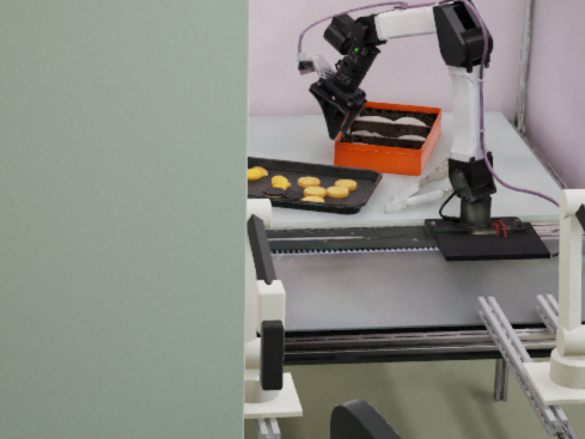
[request] Can you tell how far the orange box near column 377, row 160 is from the camera, in m? Digits only.
[reply] 4.10
[request] Is the camera closer to the spot at column 433, row 11 than to the spot at column 322, row 138?
[reply] Yes
[request] Can you tell how far the spot at column 408, row 249 is from the camera, in m? Digits only.
[reply] 3.70
[request] Give the depth of the spot at column 560, row 178 relative to the camera. Give it in m. Digits only.
[reply] 4.25
[request] Please report the distance between the lens and the spot at column 470, row 227. Give it in m. Digits only.
[reply] 3.75
[request] In this picture, how far from the camera is the spot at column 305, row 218, in m? Digits only.
[reply] 3.84
[request] what depth is the spot at column 346, row 23 at
Give it in m. Digits only.
[reply] 3.89
